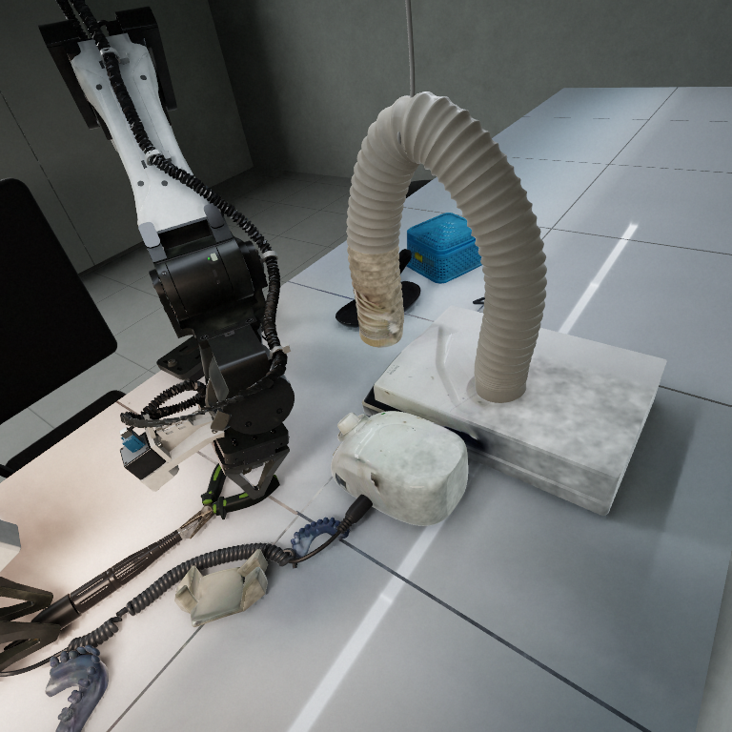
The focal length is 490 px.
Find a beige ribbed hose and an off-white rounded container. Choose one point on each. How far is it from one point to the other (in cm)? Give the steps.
Beige ribbed hose: pixel (372, 235), depth ≈ 49.0 cm
Off-white rounded container: pixel (426, 471), depth ≈ 46.9 cm
Difference across the image ≈ 23.9 cm
Depth difference = 49.0 − 46.9 = 2.1 cm
Total distance = √(difference across the image² + depth difference²) = √(23.9² + 2.1²) = 24.0 cm
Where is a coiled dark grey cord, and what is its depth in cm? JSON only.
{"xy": [102, 632], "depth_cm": 44.4}
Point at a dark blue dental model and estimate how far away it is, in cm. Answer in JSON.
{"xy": [317, 527], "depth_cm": 50.3}
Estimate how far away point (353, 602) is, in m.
0.447
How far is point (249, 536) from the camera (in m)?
0.516
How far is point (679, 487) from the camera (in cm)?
49.1
